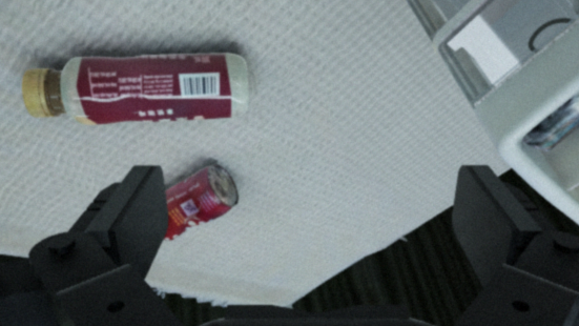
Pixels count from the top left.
(1) Check which of the dark red bottle at (161, 89) and the point at (289, 217) is farther from the camera. Format: JSON
Solution: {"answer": "point at (289, 217)"}
(2) Check which of the point at (204, 43) and the point at (50, 199) is farther from the camera. Format: JSON
Solution: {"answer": "point at (50, 199)"}
(3) Check which of the red can at (213, 201) and the point at (251, 289) is farther from the camera. Format: JSON
Solution: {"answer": "point at (251, 289)"}
(4) Check which of the point at (52, 104) and the point at (5, 136) is farther from the camera. Format: JSON
Solution: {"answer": "point at (5, 136)"}
(5) What distance is the point at (321, 41) from the camera at, in centimeters? Roughly is fine. Format: JSON
Solution: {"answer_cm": 42}
(6) how far away is the red can at (213, 201) from the point at (204, 43)
(in centimeters) Roughly is fine. Format: JSON
Solution: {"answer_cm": 16}
